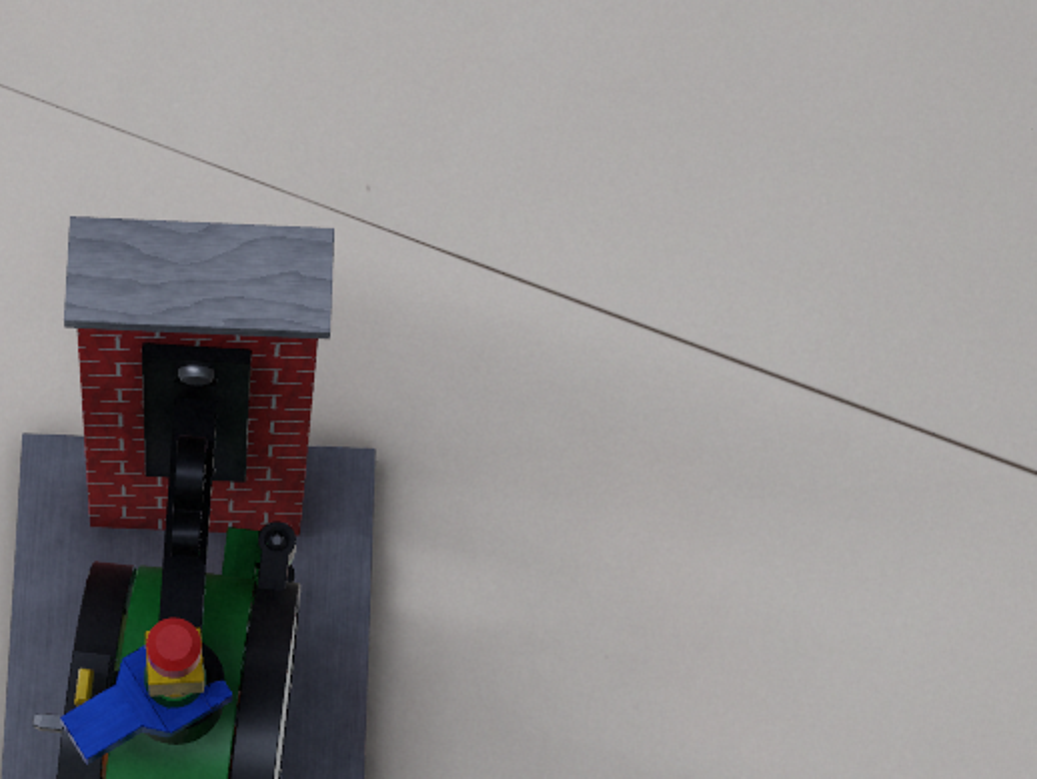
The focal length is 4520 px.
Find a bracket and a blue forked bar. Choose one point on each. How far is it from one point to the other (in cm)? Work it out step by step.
Bracket: pixel (193, 415), depth ≈ 127.1 cm
Blue forked bar: pixel (127, 711), depth ≈ 123.2 cm
Difference across the image ≈ 8.1 cm
Depth difference = 127.1 - 123.2 = 3.9 cm
Total distance = √(difference across the image² + depth difference²) = √(8.1² + 3.9²) = 9.0 cm
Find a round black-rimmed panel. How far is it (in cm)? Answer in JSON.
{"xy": [259, 739], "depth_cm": 126.3}
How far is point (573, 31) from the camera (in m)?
1.494
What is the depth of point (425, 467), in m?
1.443
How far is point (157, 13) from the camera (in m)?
1.490
